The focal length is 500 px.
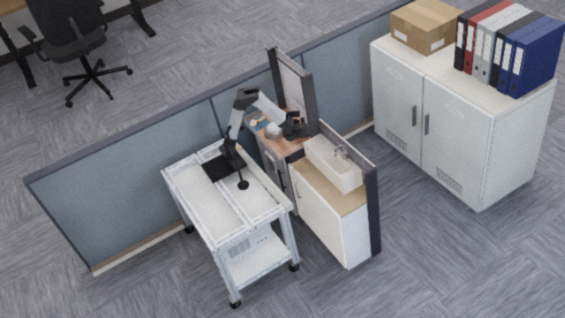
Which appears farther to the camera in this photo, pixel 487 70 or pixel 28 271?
pixel 28 271

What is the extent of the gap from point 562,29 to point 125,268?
2.527 metres

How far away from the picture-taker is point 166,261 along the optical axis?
2.869 metres

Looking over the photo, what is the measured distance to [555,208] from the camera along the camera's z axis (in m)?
2.685

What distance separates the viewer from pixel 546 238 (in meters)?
2.565

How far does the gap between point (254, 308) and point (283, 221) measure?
524 millimetres

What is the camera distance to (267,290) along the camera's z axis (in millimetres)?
2623

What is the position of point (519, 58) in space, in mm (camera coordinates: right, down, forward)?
(1022, -432, 2166)

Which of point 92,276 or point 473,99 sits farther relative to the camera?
point 92,276

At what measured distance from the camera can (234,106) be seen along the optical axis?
7.604ft

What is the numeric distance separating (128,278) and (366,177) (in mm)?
1500

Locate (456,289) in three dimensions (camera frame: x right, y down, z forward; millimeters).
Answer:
(849, 634, 2447)

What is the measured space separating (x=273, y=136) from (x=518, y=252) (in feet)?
4.520

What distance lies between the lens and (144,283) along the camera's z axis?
9.151 ft

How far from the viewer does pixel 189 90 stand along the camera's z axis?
408.8 centimetres

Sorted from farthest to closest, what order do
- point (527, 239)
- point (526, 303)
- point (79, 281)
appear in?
1. point (79, 281)
2. point (527, 239)
3. point (526, 303)

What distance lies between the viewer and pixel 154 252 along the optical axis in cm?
293.5

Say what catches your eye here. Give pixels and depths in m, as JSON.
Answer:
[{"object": "cupboard door", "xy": [309, 206], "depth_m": 2.641}]
